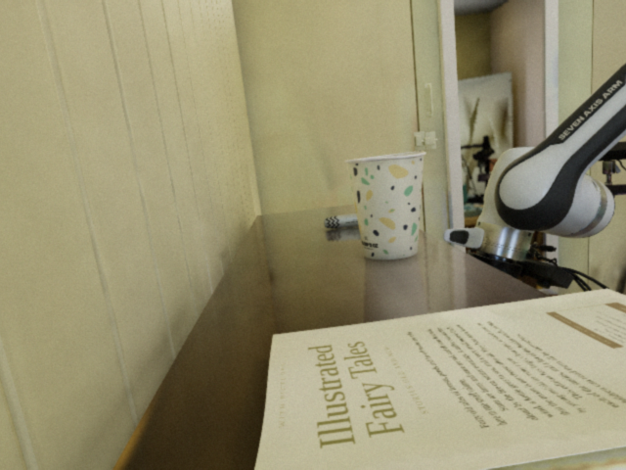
Q: I need to know: is the surface at column 420, row 10 over 200 centimetres from the camera?
(1) No
(2) Yes
A: (1)
Q: What's the camera's distance to the white spotted paper cup seen at column 383, row 196?
(1) 86.7 centimetres
(2) 40.7 centimetres
(3) 19.1 centimetres
(4) 9.0 centimetres
A: (2)
Q: What distance separates the surface at column 260, row 162 from the camera?
(1) 262.2 centimetres
(2) 134.6 centimetres
A: (2)
Q: Identify whichever of the surface at column 446, row 46 and the surface at column 130, row 383 lies farther from the camera.
(1) the surface at column 446, row 46
(2) the surface at column 130, row 383
A: (1)
Q: how far away is the white spotted paper cup seen at column 383, row 196 from the surface at column 420, row 10
(1) 164.8 centimetres
(2) 114.3 centimetres
A: (2)
Q: How far off is the surface at column 590, row 55 from whoever took this picture?
(1) 71.4 centimetres
(2) 134.2 centimetres
(3) 38.0 centimetres
A: (2)
